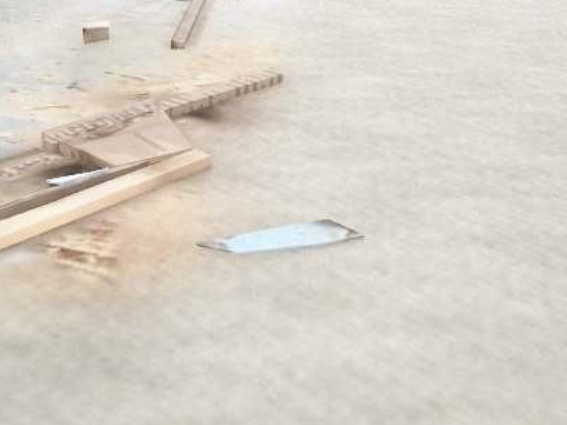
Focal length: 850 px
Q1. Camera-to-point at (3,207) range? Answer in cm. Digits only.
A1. 68.2

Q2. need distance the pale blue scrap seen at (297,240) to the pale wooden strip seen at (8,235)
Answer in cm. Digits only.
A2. 22.8

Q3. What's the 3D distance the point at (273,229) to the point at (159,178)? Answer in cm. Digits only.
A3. 13.4

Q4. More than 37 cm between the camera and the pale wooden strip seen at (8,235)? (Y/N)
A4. Y

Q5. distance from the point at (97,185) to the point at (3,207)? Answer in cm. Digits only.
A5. 9.2

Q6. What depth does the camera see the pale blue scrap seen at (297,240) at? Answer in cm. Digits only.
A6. 68.6

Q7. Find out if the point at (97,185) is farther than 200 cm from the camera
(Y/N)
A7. N

